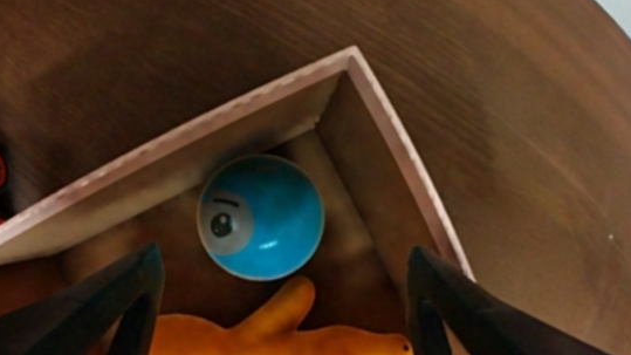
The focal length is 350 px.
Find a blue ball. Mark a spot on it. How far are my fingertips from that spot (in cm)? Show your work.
Where the fingertips would meet: pixel (285, 278), depth ≈ 9.1 cm
Blue ball: pixel (263, 230), depth ≈ 13.0 cm
Forward = object depth - fingertip depth = 13.0 - 9.1 = 3.9 cm
Right of the fingertips ≈ -0.7 cm
Down from the fingertips ≈ -0.3 cm
Straight-line distance = sqrt(forward^2 + right^2 + down^2) = sqrt(3.9^2 + (-0.7)^2 + (-0.3)^2) = 4.0 cm
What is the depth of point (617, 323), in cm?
18.0
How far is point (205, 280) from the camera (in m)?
0.180
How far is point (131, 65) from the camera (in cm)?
20.2
